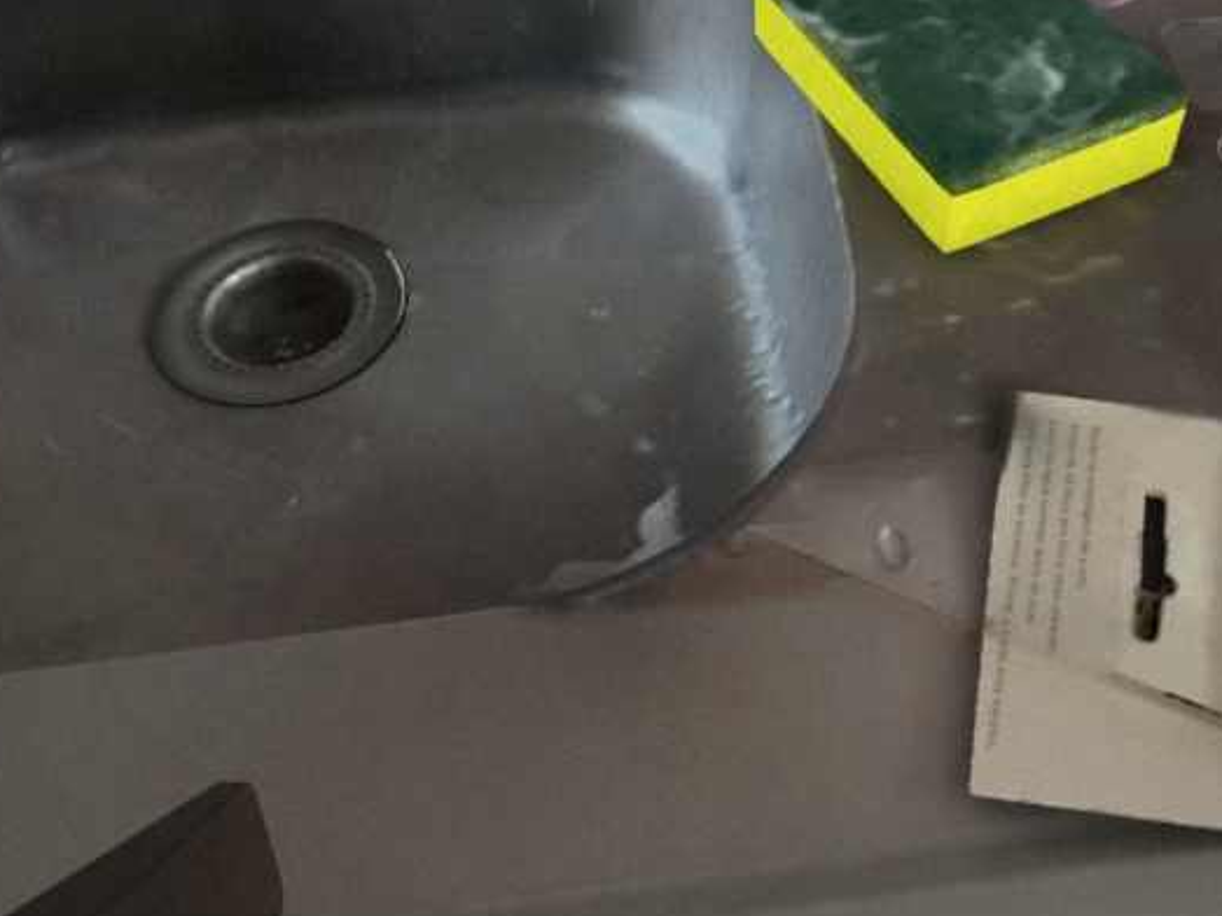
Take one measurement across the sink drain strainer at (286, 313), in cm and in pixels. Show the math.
Real size ≈ 9.5 cm
Endpoints: (154, 313), (401, 313)
Size in pixels = 401 - 154 = 247 px
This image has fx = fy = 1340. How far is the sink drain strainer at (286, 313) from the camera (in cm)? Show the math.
Depth = focal length * real size / size in pixels = 1340 * 9.5 / 247 = 51.5 cm
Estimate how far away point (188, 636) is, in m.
0.42
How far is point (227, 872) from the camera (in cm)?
10.7
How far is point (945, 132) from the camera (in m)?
0.35
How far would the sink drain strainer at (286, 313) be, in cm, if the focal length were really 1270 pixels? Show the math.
Depth = focal length * real size / size in pixels = 1270 * 9.5 / 247 = 48.8 cm
